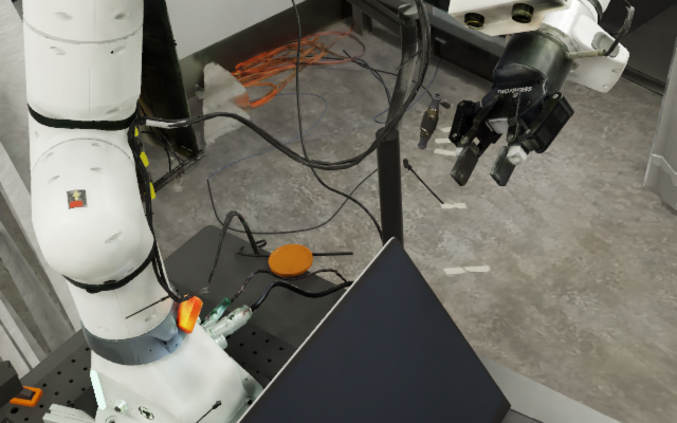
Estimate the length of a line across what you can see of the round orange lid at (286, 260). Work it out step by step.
Physical size ≈ 6.8 cm
Endpoints: (268, 260), (312, 260)
Apparent size = 312 - 268 = 44 px
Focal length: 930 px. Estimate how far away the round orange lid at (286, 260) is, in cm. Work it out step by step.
Distance = focal length * physical size / apparent size = 930 * 6.8 / 44 = 143.7 cm
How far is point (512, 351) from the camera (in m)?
2.347
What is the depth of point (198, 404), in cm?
110.2
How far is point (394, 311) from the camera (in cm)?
93.0
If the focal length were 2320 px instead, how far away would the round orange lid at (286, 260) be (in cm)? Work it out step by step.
Distance = focal length * physical size / apparent size = 2320 * 6.8 / 44 = 358.5 cm
